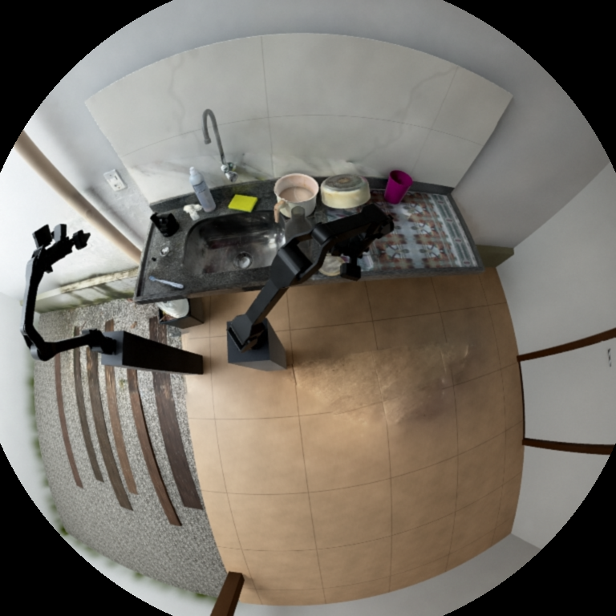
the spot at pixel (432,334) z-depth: 1.59 meters
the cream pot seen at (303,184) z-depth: 0.87 meters
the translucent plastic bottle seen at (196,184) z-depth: 0.72 meters
